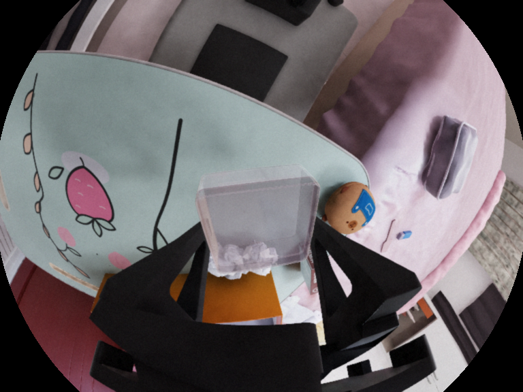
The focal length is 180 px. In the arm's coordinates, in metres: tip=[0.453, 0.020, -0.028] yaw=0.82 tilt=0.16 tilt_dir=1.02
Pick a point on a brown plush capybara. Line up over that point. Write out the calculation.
Brown plush capybara: at (355, 208)
Where the gripper would land: (257, 214)
Error right in the picture: about 0.088 m
Error up in the picture: about -0.011 m (measured in the arm's xy plane; from this camera angle, the point appears above the landing spot)
Picture right, in the arm's axes = (cos(yaw), sin(yaw)) = (cos(0.82), sin(0.82)) = (0.682, 0.731)
Picture up, in the arm's axes = (-sin(yaw), cos(yaw)) = (-0.731, 0.682)
Move = error right * picture right + error up * picture up = 0.088 * (0.682, 0.731) + (-0.011) * (-0.731, 0.682) = (0.068, 0.057) m
Goal = tip + move = (0.453, 0.020) + (0.068, 0.057) = (0.521, 0.077) m
Length of the move = sqrt(0.068^2 + 0.057^2) = 0.089 m
Lined up to begin with (within 0.02 m)? 0.089 >= 0.02, so no
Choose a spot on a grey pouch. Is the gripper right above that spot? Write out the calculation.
Grey pouch: at (449, 161)
Where the gripper would land: (257, 214)
Error right in the picture: about 0.371 m
Error up in the picture: about 0.013 m
Picture right, in the arm's axes = (cos(yaw), sin(yaw)) = (cos(0.82), sin(0.82)) = (0.682, 0.731)
Picture up, in the arm's axes = (-sin(yaw), cos(yaw)) = (-0.731, 0.682)
Move = error right * picture right + error up * picture up = 0.371 * (0.682, 0.731) + 0.013 * (-0.731, 0.682) = (0.244, 0.280) m
Goal = tip + move = (0.453, 0.020) + (0.244, 0.280) = (0.697, 0.300) m
Length of the move = sqrt(0.244^2 + 0.280^2) = 0.371 m
Lined up (within 0.02 m)? 0.371 >= 0.02, so no
